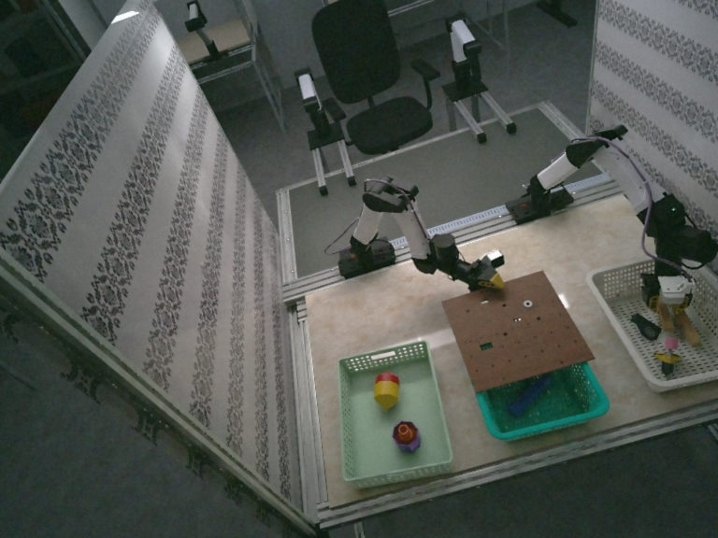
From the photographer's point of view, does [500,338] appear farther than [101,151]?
Yes

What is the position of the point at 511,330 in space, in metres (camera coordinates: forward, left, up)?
(1.170, -0.378, -0.152)

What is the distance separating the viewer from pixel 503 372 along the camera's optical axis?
110.9cm

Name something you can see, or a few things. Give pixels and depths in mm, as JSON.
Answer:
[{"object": "light green plastic basket", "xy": [368, 459], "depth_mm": 1169}, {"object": "blue gutter", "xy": [543, 382], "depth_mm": 1147}, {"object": "yellow pointed container", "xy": [384, 398], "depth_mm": 1209}, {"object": "board", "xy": [507, 362], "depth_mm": 1120}, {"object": "teal plastic basket", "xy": [491, 407], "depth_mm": 1161}]

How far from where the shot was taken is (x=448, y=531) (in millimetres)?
1716

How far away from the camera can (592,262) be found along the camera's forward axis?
1390mm

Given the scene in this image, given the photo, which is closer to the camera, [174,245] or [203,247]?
[174,245]

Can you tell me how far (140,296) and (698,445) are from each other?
6.275ft

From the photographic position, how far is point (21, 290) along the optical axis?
47.7 centimetres

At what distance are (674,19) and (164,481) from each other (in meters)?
2.512

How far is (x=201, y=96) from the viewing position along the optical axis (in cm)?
142.9

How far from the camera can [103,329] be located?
63.6cm

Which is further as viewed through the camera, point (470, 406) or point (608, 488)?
point (608, 488)

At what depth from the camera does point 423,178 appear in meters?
1.883

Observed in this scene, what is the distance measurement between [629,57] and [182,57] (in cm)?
131.1

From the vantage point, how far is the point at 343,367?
1.313 metres

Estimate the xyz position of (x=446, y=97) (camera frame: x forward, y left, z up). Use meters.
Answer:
(2.269, -0.420, 0.824)

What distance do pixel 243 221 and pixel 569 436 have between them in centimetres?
106.0
